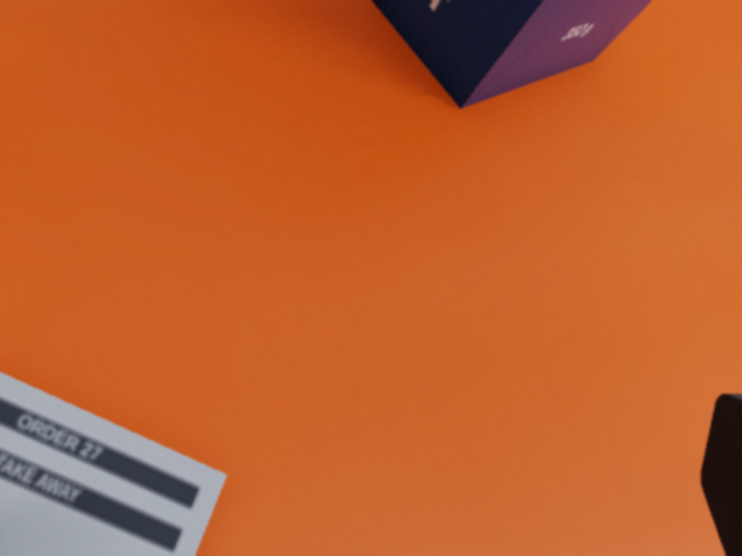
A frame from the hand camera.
end effector to point 62,549 axial	5.0 cm
distance, fingertips to point 27,437	10.9 cm
distance from fingertips to point 136,555	9.9 cm
wrist-cam vertical offset from the tool axis to point 62,549	down: 6.4 cm
